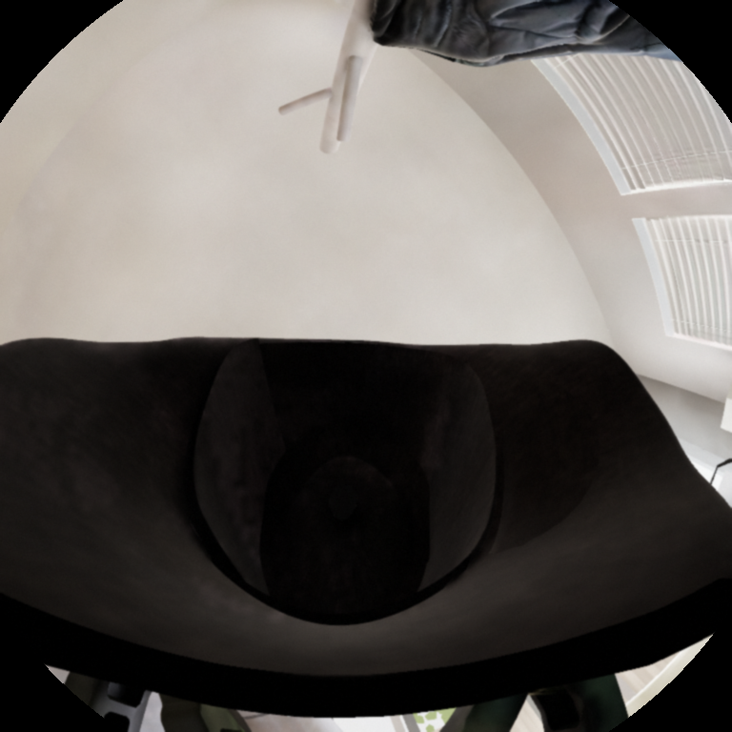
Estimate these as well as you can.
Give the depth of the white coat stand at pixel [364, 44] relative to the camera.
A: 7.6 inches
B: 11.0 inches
A

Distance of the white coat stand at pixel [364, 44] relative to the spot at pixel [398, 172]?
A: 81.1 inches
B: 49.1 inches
B

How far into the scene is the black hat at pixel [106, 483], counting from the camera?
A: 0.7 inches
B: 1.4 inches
B

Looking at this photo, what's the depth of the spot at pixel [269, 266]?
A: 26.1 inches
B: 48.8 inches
B

